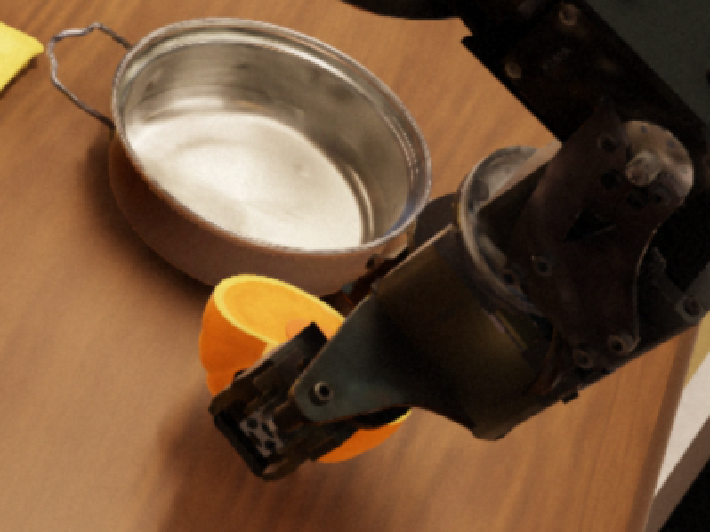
Input: Check: the surface at 45,269 nearer than 100 centimeters to camera? True or false?
Output: True.
Input: Is the surface at 504,420 nearer to the camera than the silver metal pot at 310,143, or the other way round?
Output: The surface at 504,420.
Input: By how much does the camera's distance to the surface at 130,386 exceed its distance to the surface at 671,13?
Output: 17.2 centimeters.
Input: Which is the more faraway one, the surface at 646,96 or the surface at 18,497?
Output: The surface at 18,497.
Input: What is the distance between the camera and the surface at 196,282?
Output: 67.2 centimeters.
